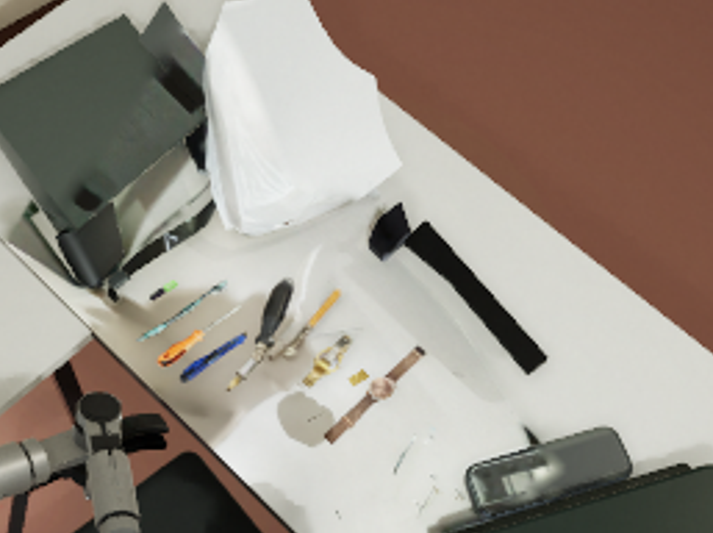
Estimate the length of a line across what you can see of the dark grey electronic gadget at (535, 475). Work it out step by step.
Actual size ≈ 25.7 cm
Endpoints: (472, 495), (626, 448)
Size in pixels = √((626 - 472)² + (495 - 448)²) = 161 px
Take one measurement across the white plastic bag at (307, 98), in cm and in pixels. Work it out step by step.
Actual size ≈ 30.8 cm
Endpoints: (208, 130), (374, 77)
Size in pixels = √((374 - 208)² + (130 - 77)²) = 174 px
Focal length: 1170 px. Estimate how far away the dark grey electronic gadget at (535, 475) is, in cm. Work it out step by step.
Distance = focal length · actual size / size in pixels = 1170 · 25.7 / 161 = 186.8 cm
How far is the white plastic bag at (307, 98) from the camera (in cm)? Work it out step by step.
Distance = focal length · actual size / size in pixels = 1170 · 30.8 / 174 = 207.1 cm
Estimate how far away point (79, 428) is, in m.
1.526
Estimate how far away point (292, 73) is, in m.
2.036
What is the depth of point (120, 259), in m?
2.007
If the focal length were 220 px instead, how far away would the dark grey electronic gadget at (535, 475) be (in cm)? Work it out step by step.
Distance = focal length · actual size / size in pixels = 220 · 25.7 / 161 = 35.1 cm
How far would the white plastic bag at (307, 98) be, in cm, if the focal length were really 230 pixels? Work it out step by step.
Distance = focal length · actual size / size in pixels = 230 · 30.8 / 174 = 40.7 cm
